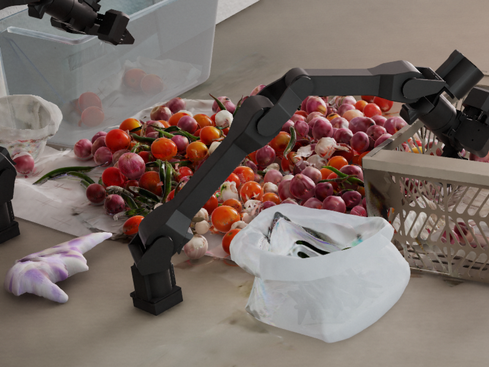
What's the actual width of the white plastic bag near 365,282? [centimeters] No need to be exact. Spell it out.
Twenty-eight centimetres
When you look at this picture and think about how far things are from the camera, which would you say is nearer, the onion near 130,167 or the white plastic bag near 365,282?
The white plastic bag
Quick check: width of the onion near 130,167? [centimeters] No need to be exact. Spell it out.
Five centimetres
